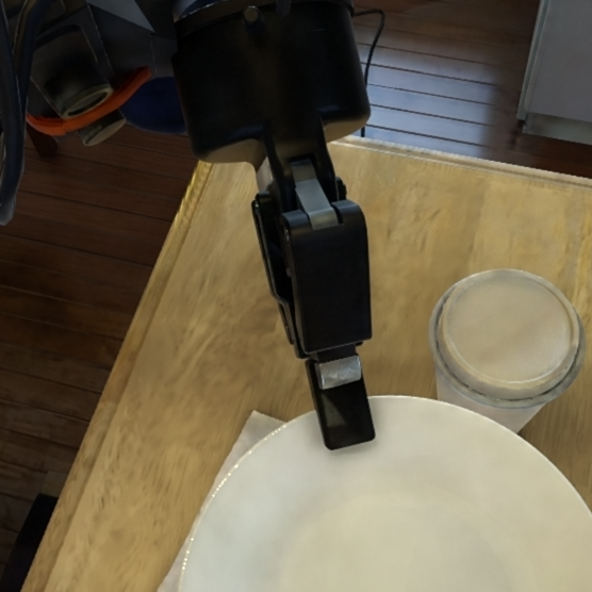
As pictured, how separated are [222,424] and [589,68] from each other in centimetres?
130.9

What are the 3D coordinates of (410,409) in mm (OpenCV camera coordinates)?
(48, 47, 356)

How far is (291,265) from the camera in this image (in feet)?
1.005

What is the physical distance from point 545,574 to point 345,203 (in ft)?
0.553

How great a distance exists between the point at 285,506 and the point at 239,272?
1.084ft

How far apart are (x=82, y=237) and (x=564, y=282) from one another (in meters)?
1.321

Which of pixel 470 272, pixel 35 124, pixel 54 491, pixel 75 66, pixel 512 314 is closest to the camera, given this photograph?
pixel 75 66

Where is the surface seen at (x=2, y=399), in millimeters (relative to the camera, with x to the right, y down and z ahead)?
(-556, 197, 1614)

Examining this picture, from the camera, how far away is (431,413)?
1.168 feet

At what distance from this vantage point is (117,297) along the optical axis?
1711 millimetres

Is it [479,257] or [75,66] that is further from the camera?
[479,257]

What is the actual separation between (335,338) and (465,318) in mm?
191

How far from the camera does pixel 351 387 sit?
1.148ft

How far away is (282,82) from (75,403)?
1.379 meters

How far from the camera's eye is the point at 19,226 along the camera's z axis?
1.811 metres

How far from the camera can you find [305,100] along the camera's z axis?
31.8cm

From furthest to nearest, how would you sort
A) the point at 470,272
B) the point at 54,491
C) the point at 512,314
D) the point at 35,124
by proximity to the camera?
1. the point at 54,491
2. the point at 470,272
3. the point at 512,314
4. the point at 35,124

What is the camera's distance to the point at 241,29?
31.7cm

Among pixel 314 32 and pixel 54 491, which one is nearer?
pixel 314 32

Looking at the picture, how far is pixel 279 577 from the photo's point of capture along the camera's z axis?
0.340 m

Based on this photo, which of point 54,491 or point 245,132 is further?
point 54,491

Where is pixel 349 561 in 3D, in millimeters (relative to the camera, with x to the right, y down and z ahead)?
(22, 107, 343)

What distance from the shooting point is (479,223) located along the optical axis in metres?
0.670
